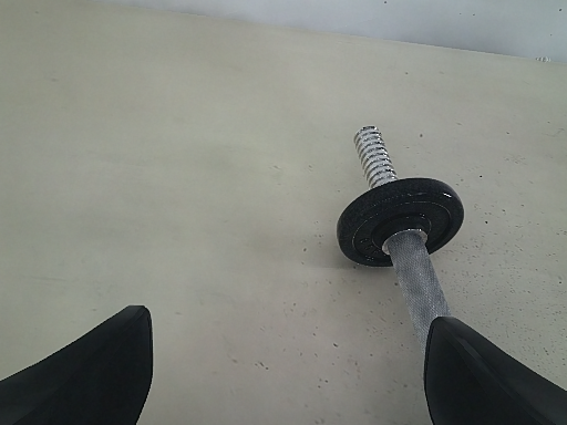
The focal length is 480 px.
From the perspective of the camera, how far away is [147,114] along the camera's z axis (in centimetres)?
47.9

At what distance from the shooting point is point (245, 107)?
1.651 feet

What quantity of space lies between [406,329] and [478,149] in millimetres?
237

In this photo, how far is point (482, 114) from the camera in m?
0.545

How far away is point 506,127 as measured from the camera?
0.535 m

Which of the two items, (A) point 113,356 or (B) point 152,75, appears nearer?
(A) point 113,356

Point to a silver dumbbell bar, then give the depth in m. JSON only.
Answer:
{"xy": [411, 261], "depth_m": 0.331}

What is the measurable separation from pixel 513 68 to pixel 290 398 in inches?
20.29

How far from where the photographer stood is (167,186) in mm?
423

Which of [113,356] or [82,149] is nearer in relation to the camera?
[113,356]

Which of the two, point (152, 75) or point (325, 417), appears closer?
point (325, 417)

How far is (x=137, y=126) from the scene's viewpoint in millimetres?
466

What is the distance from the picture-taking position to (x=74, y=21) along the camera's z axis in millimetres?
565

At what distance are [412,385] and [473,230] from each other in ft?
0.538

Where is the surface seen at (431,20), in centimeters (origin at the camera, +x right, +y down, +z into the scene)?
(18.4, -24.0, 60.2)

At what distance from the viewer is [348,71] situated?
0.567 meters

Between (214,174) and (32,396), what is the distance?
369mm

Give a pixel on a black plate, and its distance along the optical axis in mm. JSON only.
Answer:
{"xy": [442, 210], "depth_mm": 346}

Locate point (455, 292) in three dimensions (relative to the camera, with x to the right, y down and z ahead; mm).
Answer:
(139, 65, 389)
